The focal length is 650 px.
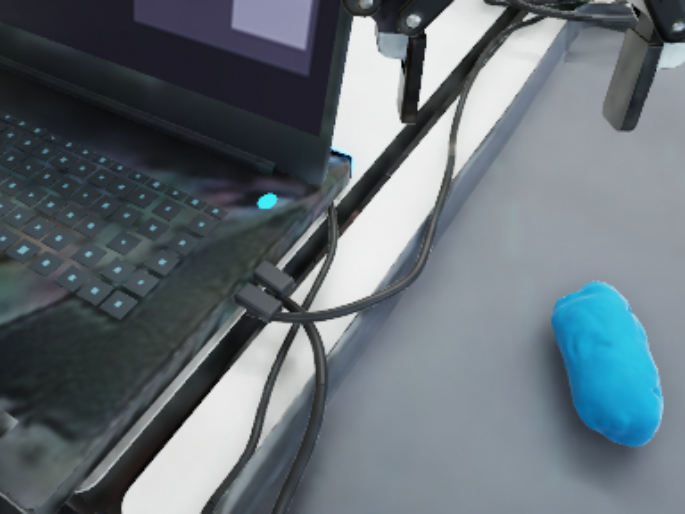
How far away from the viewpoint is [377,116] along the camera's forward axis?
53.2 cm

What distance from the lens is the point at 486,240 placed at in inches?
17.73

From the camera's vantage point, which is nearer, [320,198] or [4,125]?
[320,198]

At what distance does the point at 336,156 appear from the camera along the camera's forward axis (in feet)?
1.517

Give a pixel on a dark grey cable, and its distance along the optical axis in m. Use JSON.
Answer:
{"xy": [313, 425], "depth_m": 0.328}

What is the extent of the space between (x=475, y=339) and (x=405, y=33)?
208mm

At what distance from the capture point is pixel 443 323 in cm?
40.2

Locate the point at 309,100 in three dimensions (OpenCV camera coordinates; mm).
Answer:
(-21, -100, 413)

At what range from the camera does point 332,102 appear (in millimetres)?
406

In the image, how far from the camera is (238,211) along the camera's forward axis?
42.3 cm

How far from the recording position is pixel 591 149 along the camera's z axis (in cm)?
51.8

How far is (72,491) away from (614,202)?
15.66 inches

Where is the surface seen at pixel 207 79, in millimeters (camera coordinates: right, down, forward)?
(-93, -123, 445)

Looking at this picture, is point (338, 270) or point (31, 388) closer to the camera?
point (31, 388)

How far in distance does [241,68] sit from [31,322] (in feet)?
0.680

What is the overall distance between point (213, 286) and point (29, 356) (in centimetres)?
10.7

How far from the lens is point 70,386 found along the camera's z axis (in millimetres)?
333

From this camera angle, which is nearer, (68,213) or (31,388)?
(31,388)
